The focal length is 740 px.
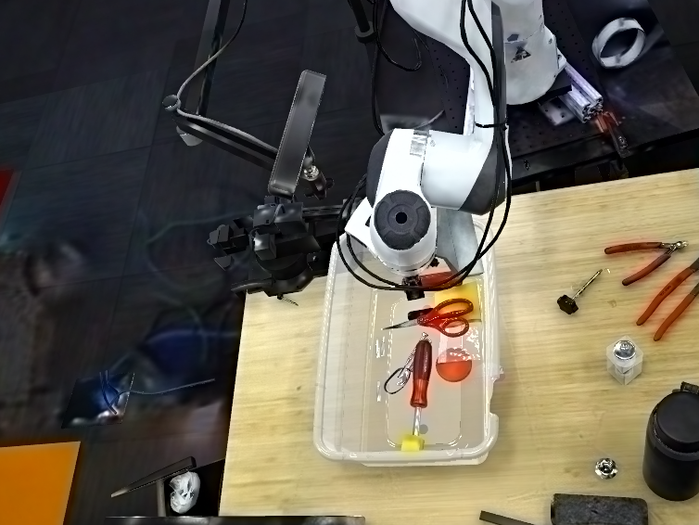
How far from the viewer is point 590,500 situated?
102.0 cm

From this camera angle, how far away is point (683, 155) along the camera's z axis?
7.274ft

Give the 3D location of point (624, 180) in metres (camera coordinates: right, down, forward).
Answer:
(0.490, -0.146, 1.311)

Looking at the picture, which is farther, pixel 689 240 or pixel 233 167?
pixel 233 167

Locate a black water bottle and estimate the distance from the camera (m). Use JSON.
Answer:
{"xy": [687, 472], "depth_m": 0.895}

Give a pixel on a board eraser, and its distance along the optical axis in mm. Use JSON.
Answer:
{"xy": [624, 512], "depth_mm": 999}

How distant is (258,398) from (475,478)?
1.344 ft

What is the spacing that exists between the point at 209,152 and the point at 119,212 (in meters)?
0.41

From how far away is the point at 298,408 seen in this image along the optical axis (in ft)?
4.16

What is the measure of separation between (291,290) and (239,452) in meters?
0.31

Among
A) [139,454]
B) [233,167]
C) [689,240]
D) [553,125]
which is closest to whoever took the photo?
[689,240]

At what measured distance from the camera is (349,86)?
2.81 m

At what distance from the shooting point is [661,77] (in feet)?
4.70

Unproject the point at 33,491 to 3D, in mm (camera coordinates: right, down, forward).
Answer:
(-974, 706, 2281)

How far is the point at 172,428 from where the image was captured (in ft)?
7.40

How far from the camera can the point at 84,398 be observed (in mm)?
2411

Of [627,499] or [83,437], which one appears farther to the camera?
[83,437]

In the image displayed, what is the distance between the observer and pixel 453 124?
1502 millimetres

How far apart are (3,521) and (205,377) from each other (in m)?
0.75
